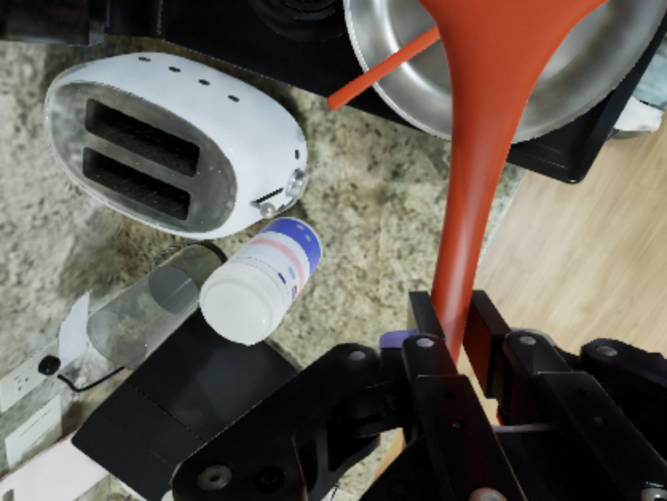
What is the distance between the camera and the white toaster at [136, 131]? Roughly is fine. -> From the viewpoint of this photo, the white toaster at [136, 131] is 23 in away.
What is the distance between the camera and the wipes canister at [251, 287]? Roughly is fine. -> From the viewpoint of this photo, the wipes canister at [251, 287] is 22 in away.
What is the distance between the camera and the transparent water tank at [173, 286]? Roughly is fine. -> From the viewpoint of this photo, the transparent water tank at [173, 286] is 27 in away.
What is the distance between the camera and pixel [280, 189]? Roughly is fine. -> From the viewpoint of this photo, pixel [280, 189] is 24 in away.
What is the distance between the camera and pixel [323, 152]? Roughly is fine. -> From the viewpoint of this photo, pixel [323, 152] is 27 in away.
What is the distance between the camera and pixel [195, 474]? Roughly is fine. -> From the viewpoint of this photo, pixel [195, 474] is 3 in away.
